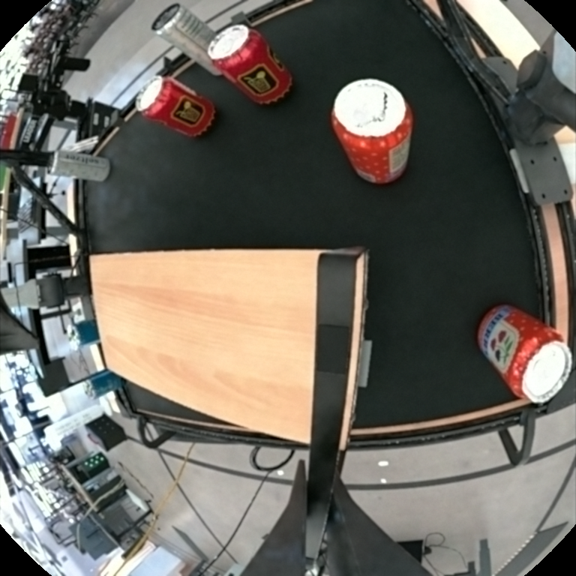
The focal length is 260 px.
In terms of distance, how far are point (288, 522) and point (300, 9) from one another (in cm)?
58.9

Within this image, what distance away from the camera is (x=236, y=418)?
26.3cm

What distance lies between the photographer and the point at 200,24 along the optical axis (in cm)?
20.9

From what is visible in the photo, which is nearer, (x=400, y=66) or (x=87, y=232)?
(x=400, y=66)

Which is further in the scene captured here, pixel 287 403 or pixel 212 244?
pixel 212 244

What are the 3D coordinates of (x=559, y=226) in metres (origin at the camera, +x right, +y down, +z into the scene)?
(0.336, -0.076, 0.182)

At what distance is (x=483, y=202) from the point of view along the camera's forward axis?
224 millimetres

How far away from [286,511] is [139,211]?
0.52 m

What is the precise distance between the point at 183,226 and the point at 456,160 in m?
0.40

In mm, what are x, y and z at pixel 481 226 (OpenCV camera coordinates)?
(221, -70, 230)

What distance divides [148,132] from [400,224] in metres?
0.50

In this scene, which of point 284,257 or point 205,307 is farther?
point 205,307

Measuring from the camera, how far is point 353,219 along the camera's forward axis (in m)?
0.29

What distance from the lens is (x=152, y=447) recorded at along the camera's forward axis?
0.50 meters

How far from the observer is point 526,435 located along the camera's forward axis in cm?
18.6

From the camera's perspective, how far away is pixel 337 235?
29.8 cm

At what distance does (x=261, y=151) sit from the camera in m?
0.32
